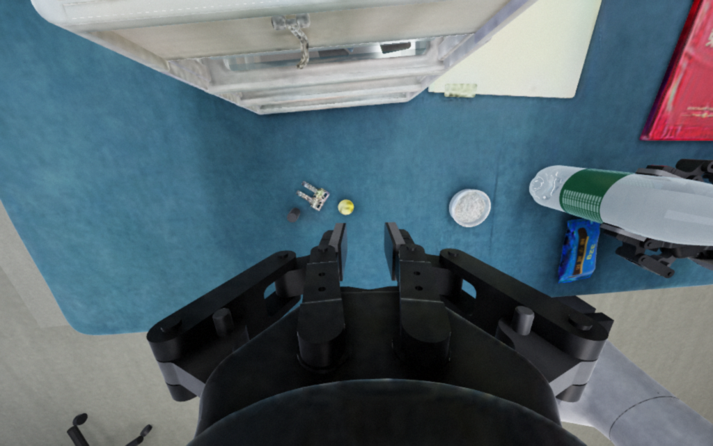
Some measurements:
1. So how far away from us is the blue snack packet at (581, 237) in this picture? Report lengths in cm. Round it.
About 39 cm from the camera.
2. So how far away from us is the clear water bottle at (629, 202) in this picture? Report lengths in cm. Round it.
About 24 cm from the camera.
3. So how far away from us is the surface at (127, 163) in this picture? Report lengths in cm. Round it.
About 33 cm from the camera.
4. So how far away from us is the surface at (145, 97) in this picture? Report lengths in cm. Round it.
About 30 cm from the camera.
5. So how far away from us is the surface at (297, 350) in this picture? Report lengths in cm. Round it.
About 6 cm from the camera.
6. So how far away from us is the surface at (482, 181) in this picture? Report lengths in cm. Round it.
About 37 cm from the camera.
